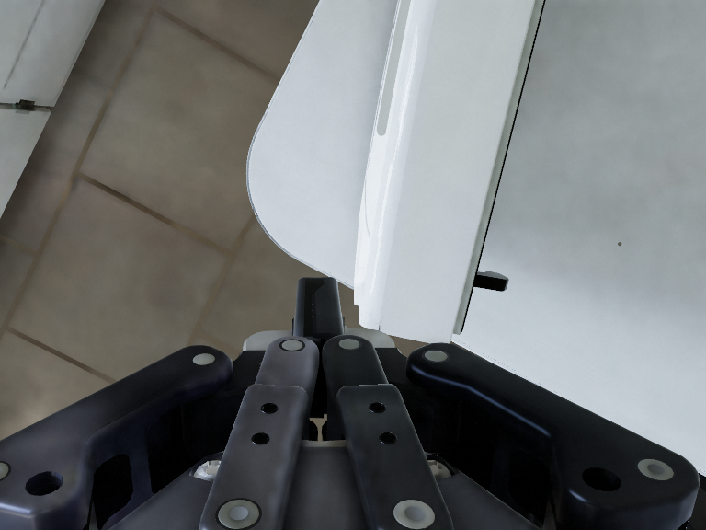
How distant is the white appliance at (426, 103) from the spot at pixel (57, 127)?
3.9ft
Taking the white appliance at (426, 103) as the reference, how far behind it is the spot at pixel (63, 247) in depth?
3.5ft
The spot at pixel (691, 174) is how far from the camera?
1.8ft
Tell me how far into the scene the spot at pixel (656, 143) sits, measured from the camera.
1.8ft
